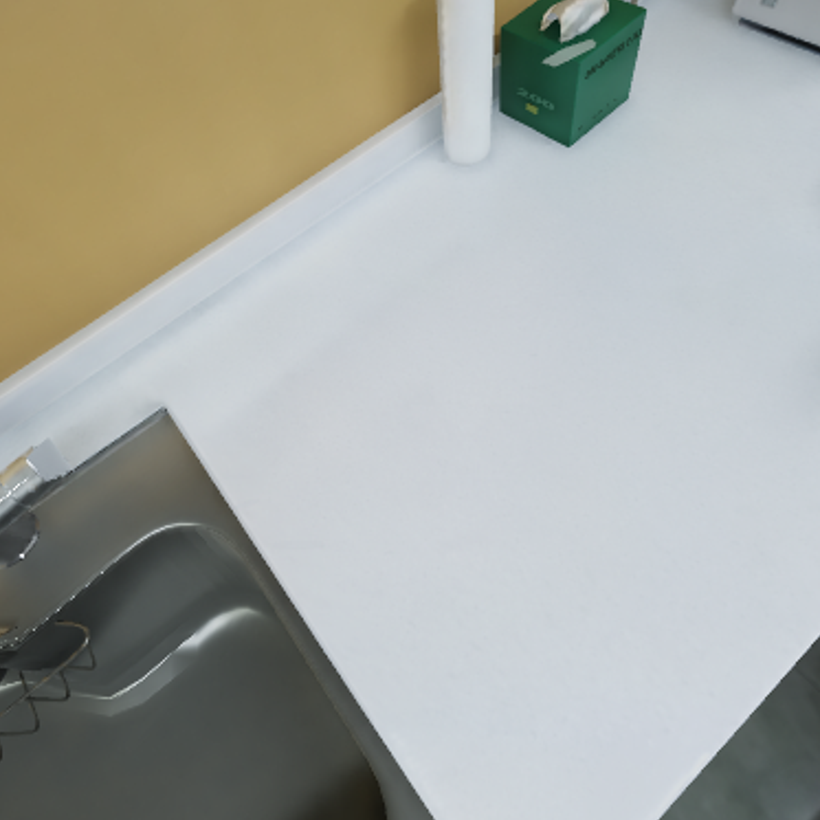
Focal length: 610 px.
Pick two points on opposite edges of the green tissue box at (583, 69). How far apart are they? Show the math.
Real size: about 17.2 cm
Edge pixels: (501, 39), (630, 86)
Size in the image = sqrt((630 - 501)^2 + (86 - 39)^2) = 137 px
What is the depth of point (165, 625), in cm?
67.7
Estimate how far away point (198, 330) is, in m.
0.678
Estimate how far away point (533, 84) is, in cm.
71.7
